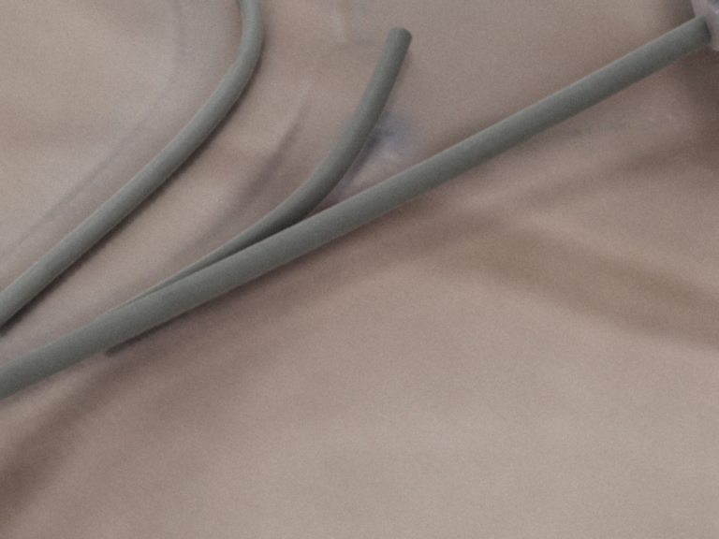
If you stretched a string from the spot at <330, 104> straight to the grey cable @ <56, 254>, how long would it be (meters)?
0.078 m
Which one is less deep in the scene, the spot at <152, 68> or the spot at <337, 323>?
the spot at <337, 323>
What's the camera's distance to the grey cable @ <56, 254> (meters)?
0.304 m
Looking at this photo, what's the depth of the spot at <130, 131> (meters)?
0.331 m
